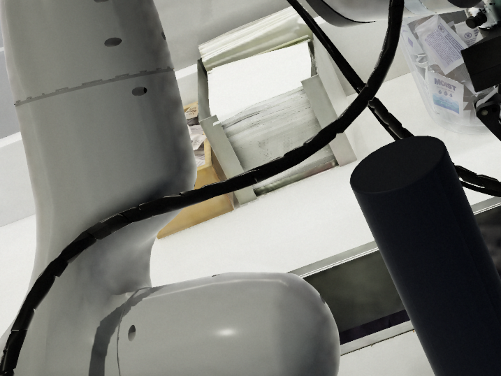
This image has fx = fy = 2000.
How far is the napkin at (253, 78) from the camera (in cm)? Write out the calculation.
Real size ≈ 12.0 cm
Edges: (208, 99), (309, 53)
Apparent size = √((309 - 208)² + (99 - 53)²) = 111 px
Distance from the camera = focal length · real size / apparent size = 2000 · 12.0 / 111 = 216.2 cm
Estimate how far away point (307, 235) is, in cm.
206.9
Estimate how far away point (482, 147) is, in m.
2.08
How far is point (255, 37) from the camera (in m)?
2.24
